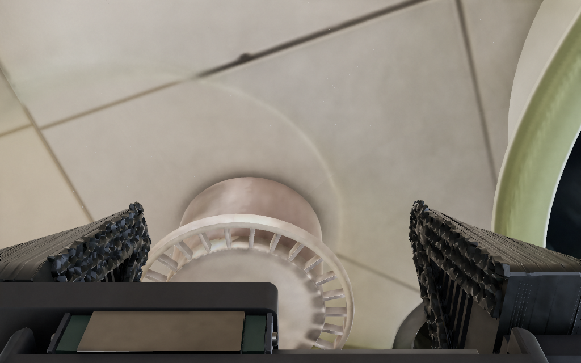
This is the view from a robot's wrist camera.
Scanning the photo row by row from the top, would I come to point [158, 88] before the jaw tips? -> Yes.
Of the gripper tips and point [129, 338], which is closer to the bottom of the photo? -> Point [129, 338] is nearer the bottom of the photo than the gripper tips.
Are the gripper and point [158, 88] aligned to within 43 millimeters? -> no
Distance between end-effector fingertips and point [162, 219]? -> Approximately 273 millimeters.
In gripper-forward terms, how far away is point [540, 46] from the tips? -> 116 millimeters from the fingertips.
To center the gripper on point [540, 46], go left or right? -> right
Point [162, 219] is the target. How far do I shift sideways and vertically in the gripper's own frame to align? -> To center point [162, 219] on the tool axis, the gripper moves 96 millimeters left and 135 millimeters down.
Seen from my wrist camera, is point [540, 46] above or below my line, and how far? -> 29 millimeters up in the tool frame.
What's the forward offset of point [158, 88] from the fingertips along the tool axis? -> Point [158, 88]: 218 millimeters.
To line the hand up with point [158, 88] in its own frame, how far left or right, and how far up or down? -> Move the gripper 88 millimeters left and 28 millimeters down.
